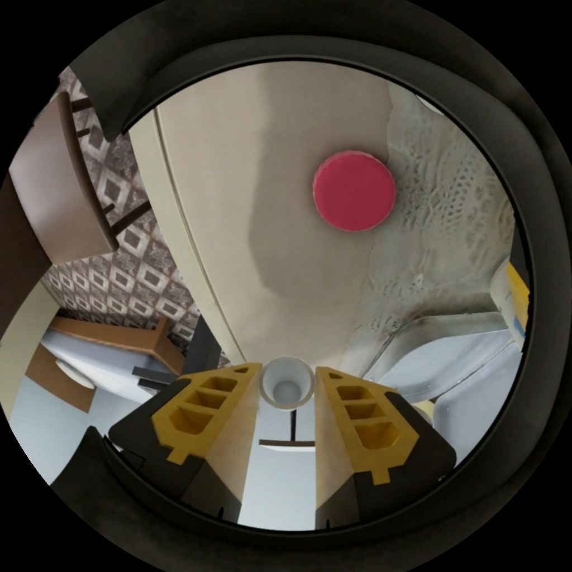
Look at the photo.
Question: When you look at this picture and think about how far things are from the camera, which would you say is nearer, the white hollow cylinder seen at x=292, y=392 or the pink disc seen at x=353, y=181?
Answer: the pink disc

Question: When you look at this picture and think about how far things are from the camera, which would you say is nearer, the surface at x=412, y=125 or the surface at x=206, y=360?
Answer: the surface at x=412, y=125

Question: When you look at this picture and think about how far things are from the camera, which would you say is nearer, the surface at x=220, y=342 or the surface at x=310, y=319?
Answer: the surface at x=310, y=319

